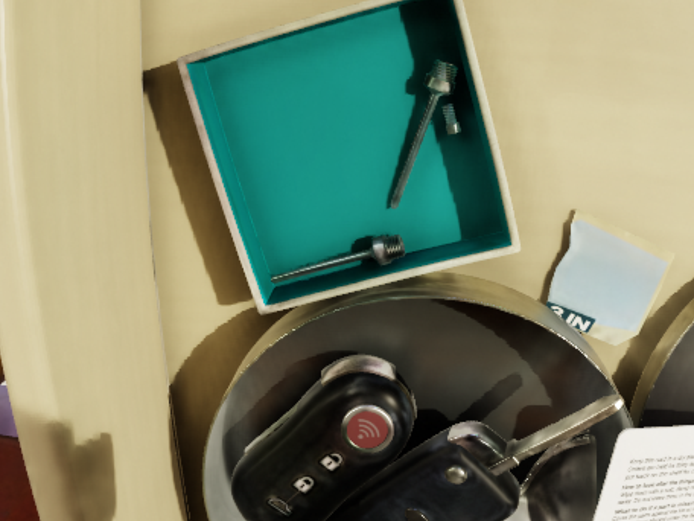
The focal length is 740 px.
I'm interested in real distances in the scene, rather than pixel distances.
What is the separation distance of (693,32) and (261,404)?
0.547 feet

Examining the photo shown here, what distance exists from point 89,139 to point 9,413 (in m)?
1.170

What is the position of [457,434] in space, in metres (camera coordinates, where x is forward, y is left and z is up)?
(0.198, -0.030, -0.048)

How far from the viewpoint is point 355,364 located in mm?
203

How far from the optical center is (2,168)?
0.137m

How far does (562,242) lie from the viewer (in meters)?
0.203

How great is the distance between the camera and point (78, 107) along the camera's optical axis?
0.533 ft

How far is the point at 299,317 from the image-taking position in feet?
0.655

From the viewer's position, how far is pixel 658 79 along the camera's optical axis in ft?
0.615

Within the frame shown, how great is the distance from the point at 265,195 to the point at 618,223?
0.099m

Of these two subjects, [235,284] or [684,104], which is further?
[235,284]

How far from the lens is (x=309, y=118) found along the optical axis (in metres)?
0.199

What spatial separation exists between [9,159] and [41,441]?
62 mm

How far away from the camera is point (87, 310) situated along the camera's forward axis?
0.170 metres

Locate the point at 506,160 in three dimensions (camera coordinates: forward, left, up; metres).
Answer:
(0.199, -0.043, 0.028)

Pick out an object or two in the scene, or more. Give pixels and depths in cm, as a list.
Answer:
- white card (662, 469): 19.2 cm
- black flip key (445, 468): 19.8 cm
- light blue wrapper (618, 284): 20.2 cm
- black car key fob (346, 445): 20.2 cm

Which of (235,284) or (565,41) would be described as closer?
(565,41)
